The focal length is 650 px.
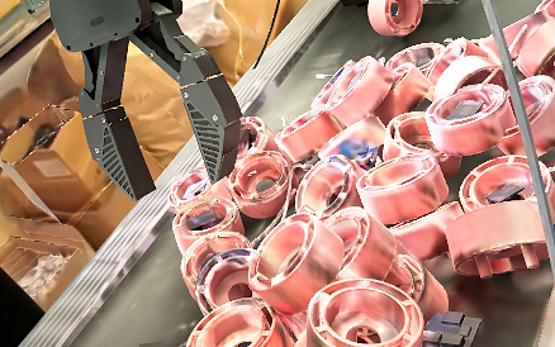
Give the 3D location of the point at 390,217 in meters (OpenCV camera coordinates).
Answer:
(0.072, 0.028, 0.416)

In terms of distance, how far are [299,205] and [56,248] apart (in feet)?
5.197

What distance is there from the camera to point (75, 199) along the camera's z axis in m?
1.828

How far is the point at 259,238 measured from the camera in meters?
0.504

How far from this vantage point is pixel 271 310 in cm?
36.9

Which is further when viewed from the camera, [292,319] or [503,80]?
[503,80]

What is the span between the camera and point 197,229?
0.523 metres

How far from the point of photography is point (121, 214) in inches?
75.49

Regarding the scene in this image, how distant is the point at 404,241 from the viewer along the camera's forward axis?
387 mm

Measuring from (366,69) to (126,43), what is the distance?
0.189 m

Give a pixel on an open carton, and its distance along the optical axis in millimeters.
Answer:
(71, 177), 1815 millimeters

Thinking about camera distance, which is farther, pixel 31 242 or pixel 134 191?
pixel 31 242

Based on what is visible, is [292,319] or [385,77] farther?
[385,77]

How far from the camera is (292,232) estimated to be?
0.390 metres

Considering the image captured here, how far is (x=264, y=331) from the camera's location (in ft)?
1.175

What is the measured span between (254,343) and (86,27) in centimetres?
25.8

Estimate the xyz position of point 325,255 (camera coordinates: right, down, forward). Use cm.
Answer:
(2.6, 4.5, 35.8)

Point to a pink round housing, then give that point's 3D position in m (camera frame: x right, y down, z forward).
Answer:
(378, 303), at (0.051, 0.066, 0.332)

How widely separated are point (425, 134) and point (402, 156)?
0.047 meters
